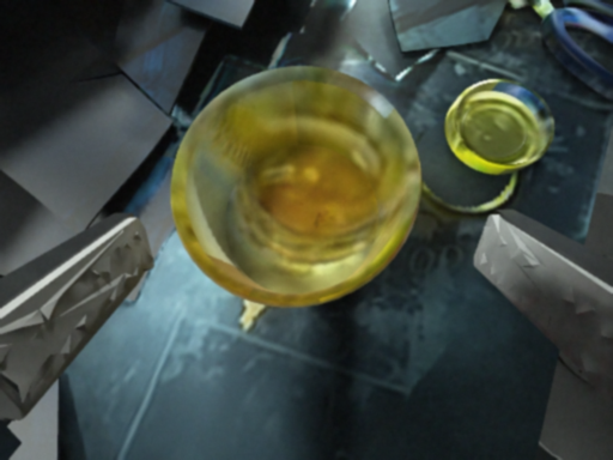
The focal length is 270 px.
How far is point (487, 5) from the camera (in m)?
0.175
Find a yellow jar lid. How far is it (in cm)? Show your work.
Pixel: (523, 127)
Edge pixels: (464, 162), (535, 91)
Size in pixels = sqrt((535 - 464)^2 + (162 - 91)^2) = 100 px
True size: about 6.2 cm
Distance from the camera = focal length * true size / size in pixels = 270 * 6.2 / 100 = 16.7 cm
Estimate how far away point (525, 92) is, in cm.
16.4
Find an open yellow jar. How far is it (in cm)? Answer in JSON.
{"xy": [296, 193], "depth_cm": 9.8}
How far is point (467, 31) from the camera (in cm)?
17.6
